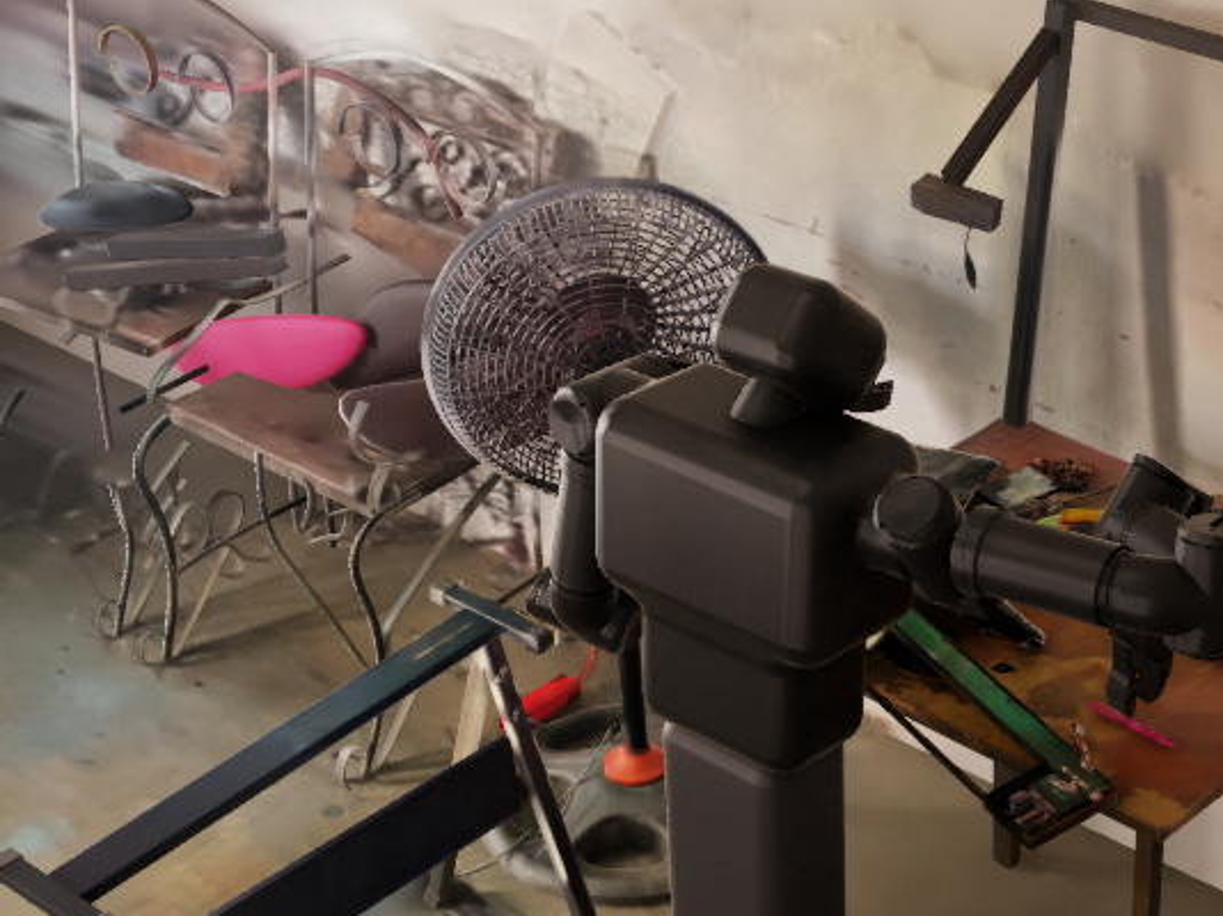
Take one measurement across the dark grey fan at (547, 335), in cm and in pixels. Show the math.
Physical size ≈ 47.6 cm
Edge pixels: (444, 421), (710, 201)
Size in the image = sqrt((710 - 444)^2 + (421 - 201)^2) = 345 px
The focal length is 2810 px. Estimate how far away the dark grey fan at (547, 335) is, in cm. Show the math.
Depth = focal length * physical size / size in the image = 2810 * 47.6 / 345 = 387.7 cm
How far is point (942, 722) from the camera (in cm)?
326.5
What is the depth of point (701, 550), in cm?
296.2
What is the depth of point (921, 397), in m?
4.20
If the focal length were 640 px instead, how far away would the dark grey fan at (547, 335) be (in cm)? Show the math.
Depth = focal length * physical size / size in the image = 640 * 47.6 / 345 = 88.3 cm
